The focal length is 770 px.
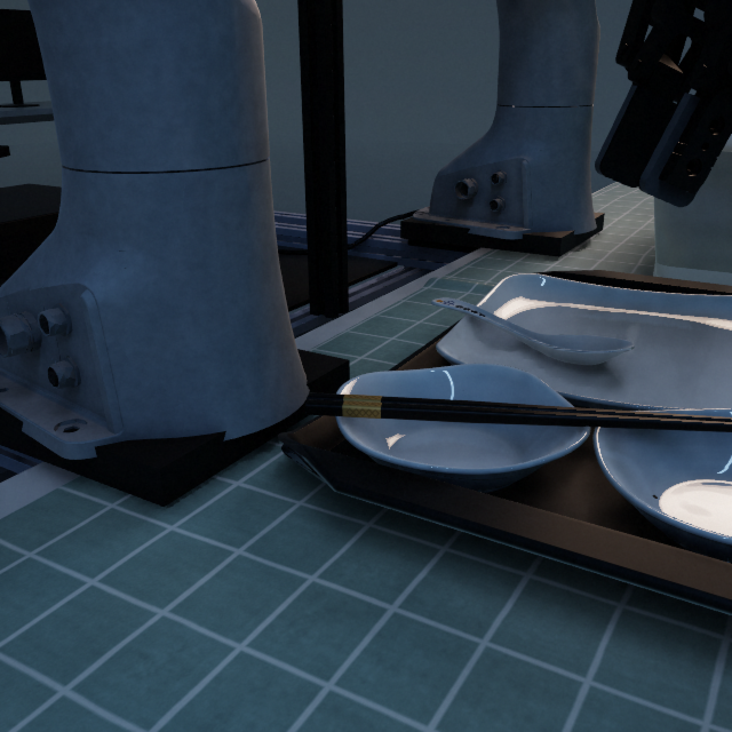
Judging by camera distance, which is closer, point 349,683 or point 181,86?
point 349,683

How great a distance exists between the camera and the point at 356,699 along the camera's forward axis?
10.55 inches

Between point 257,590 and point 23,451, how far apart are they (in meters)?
0.191

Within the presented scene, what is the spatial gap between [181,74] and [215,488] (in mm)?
204

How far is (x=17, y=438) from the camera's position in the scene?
43.4 cm

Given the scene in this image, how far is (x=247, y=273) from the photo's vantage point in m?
0.409

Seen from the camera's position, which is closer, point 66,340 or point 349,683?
point 349,683

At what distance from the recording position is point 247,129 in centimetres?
39.1

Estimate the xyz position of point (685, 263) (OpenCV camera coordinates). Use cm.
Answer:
(29.7, -9.5, 71.6)

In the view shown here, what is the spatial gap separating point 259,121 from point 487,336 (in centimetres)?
25.0

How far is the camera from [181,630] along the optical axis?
30.1 cm

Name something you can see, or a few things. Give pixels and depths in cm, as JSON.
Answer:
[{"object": "black chopsticks", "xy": [414, 412], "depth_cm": 39.3}, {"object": "white spoon", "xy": [595, 356], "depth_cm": 50.3}]

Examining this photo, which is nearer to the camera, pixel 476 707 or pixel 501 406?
pixel 476 707

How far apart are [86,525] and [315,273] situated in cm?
46.2

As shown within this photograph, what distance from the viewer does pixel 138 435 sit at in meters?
0.403

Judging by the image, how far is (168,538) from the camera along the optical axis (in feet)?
1.183

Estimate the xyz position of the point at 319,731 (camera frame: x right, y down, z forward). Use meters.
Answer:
(-0.015, 0.121, 0.255)

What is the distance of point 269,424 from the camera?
428mm
